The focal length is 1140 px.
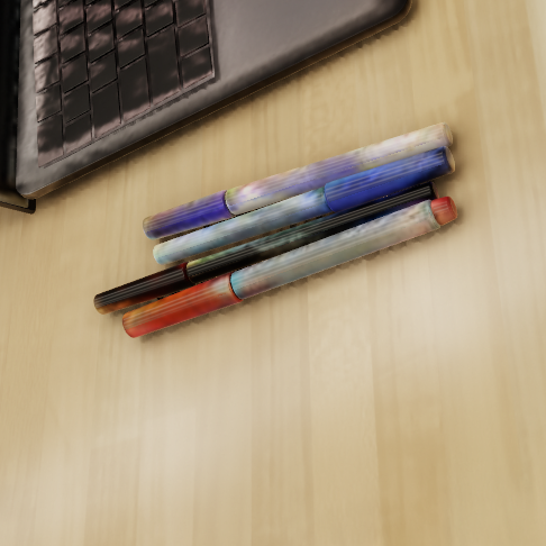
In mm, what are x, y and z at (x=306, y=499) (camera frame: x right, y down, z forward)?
(12, 83, 413)

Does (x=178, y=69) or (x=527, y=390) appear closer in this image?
(x=527, y=390)

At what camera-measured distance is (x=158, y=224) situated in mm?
507

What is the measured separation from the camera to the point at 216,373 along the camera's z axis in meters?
0.464

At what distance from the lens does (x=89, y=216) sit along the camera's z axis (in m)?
0.552

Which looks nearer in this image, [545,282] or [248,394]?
[545,282]

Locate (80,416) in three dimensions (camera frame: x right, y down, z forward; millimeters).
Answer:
(-82, 62, 493)

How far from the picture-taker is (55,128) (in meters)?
0.574

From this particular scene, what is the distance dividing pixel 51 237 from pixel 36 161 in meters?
0.040

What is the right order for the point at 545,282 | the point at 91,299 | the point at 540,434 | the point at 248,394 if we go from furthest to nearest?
the point at 91,299, the point at 248,394, the point at 545,282, the point at 540,434

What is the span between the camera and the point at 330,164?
471 millimetres

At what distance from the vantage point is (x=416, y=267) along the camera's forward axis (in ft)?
1.433

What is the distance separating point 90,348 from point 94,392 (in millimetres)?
23

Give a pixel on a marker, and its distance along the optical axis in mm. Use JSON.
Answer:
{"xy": [314, 257], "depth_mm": 452}

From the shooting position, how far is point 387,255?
44.7 cm

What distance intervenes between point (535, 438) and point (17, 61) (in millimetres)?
373

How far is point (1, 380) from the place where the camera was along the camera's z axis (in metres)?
0.530

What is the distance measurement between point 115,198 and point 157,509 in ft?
0.543
